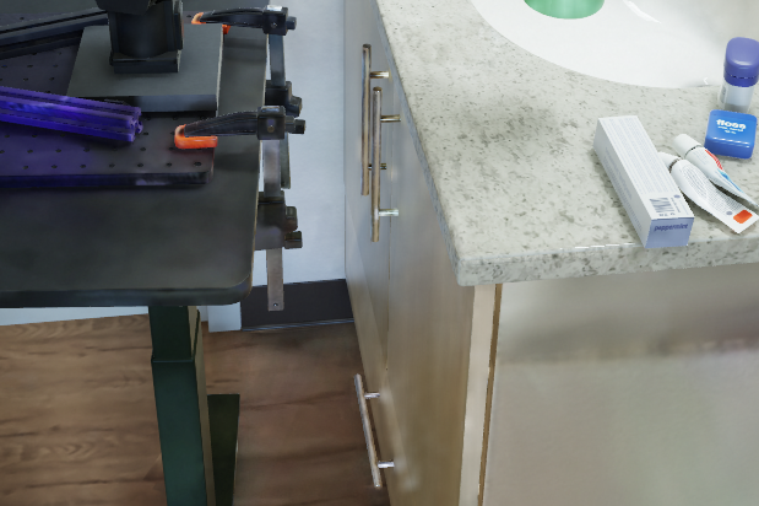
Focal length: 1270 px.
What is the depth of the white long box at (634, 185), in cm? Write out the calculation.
True span ~ 4.5 cm
Opposite edges: (618, 195), (666, 168)
Apparent span = sqrt((666 - 618)**2 + (195 - 168)**2) = 55 px
Distance = focal length * true span / apparent span = 1270 * 4.5 / 55 = 103.9 cm
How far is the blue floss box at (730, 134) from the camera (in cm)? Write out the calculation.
True span ~ 4.1 cm
Opposite edges: (706, 130), (755, 138)
Apparent span = sqrt((755 - 706)**2 + (138 - 130)**2) = 50 px
Distance = focal length * true span / apparent span = 1270 * 4.1 / 50 = 104.1 cm
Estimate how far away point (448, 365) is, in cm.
118.1
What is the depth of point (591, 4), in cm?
105.8
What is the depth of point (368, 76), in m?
1.437
